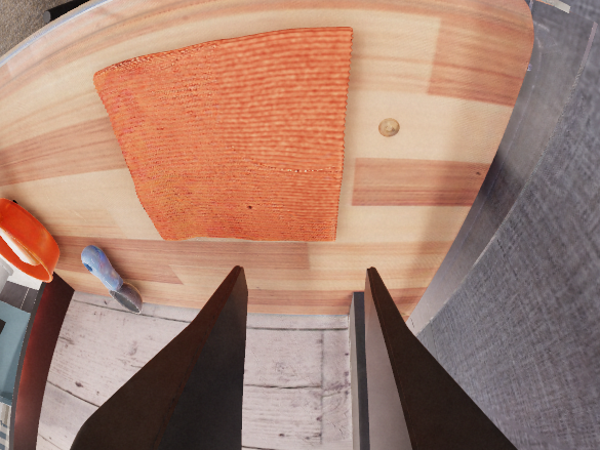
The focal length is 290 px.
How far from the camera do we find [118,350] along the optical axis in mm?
230

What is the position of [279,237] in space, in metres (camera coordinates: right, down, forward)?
(-0.011, 0.007, 0.155)

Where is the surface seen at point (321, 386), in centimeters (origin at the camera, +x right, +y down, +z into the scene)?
(1.5, 13.1, 20.6)

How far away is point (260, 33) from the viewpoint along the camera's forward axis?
0.259ft

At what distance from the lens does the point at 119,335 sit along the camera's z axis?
24.0cm

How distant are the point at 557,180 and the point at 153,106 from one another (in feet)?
0.58

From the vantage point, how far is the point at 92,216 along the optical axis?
0.526 ft

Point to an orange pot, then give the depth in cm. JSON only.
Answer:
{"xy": [33, 232], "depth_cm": 16.0}

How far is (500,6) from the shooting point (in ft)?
0.19

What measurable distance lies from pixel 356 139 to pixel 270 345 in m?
0.19

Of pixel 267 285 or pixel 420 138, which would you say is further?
pixel 267 285

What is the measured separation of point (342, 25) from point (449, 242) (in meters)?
0.14

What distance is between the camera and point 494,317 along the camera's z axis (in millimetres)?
155

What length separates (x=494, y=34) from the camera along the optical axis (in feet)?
0.22

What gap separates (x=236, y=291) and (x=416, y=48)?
0.326 feet

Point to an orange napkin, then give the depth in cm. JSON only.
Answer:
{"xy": [235, 144], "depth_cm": 10.9}

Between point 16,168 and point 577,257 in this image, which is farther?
point 16,168

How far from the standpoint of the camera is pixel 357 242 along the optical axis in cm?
16.2
